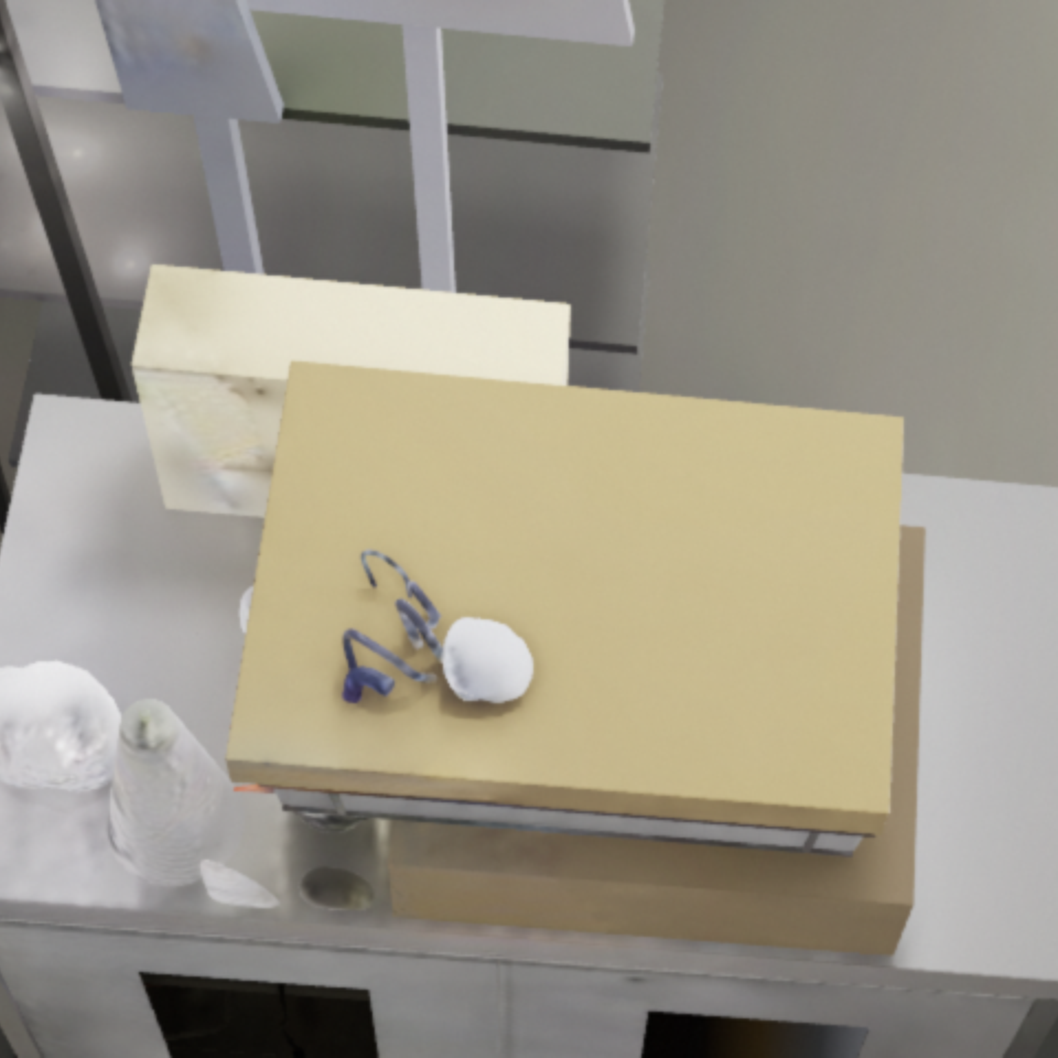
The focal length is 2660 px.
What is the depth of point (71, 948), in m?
2.183
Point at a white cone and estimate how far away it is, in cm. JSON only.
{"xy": [159, 790], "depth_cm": 199.2}
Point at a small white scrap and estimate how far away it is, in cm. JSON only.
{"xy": [230, 880], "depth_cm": 204.3}
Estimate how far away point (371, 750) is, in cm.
187.8
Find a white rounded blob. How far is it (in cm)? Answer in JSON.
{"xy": [468, 664], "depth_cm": 188.9}
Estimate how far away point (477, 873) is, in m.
2.015
